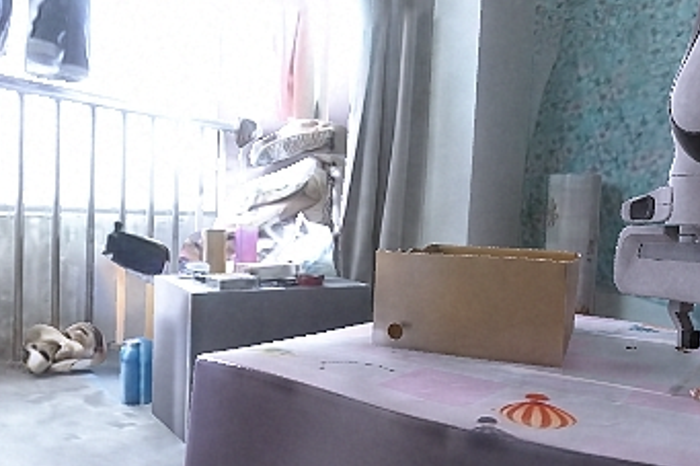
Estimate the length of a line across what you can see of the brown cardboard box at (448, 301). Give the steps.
Real size ≈ 24.9 cm
Opposite edges: (374, 296), (574, 310)
Apparent size = √((574 - 374)² + (310 - 296)²) = 200 px
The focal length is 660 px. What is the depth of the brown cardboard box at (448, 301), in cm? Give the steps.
Depth = focal length · real size / apparent size = 660 · 24.9 / 200 = 82.2 cm
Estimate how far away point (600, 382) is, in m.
0.692
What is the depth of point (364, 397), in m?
0.605
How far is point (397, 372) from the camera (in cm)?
69.2
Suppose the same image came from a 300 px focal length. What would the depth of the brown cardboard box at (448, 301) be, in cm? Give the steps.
Depth = focal length · real size / apparent size = 300 · 24.9 / 200 = 37.4 cm
